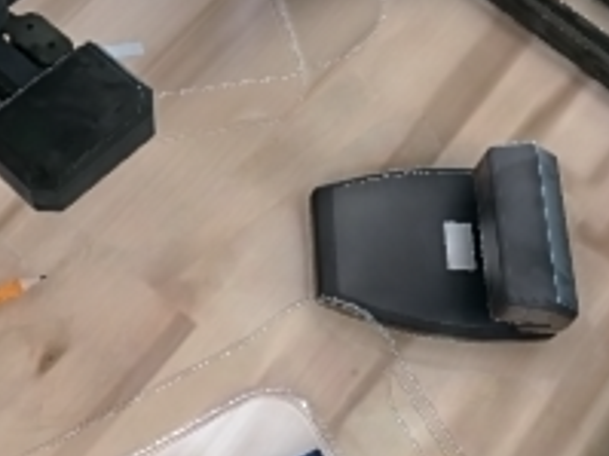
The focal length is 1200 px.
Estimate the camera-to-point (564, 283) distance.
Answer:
660 millimetres
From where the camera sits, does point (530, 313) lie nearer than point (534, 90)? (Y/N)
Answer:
Y
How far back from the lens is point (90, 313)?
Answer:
641 millimetres
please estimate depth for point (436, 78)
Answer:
756 millimetres
